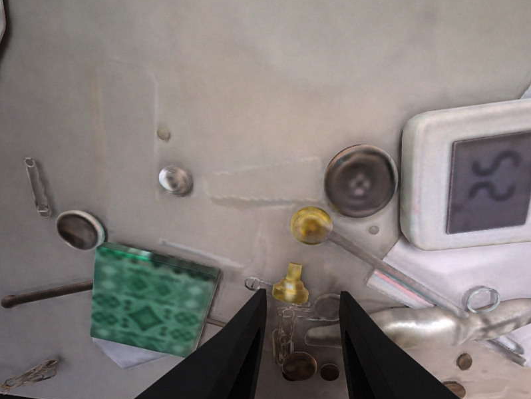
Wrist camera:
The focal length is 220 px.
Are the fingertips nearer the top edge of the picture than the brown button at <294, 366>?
Yes

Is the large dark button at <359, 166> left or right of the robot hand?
Right

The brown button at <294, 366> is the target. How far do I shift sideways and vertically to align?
0.5 centimeters left, then 5.9 centimeters down

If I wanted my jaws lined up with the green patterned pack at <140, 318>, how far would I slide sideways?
8.8 centimeters left

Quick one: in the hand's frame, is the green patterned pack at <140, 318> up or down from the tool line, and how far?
2.4 centimeters down

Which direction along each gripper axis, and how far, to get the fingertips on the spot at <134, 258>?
8.1 centimeters left, then 1.5 centimeters up, then 0.7 centimeters forward

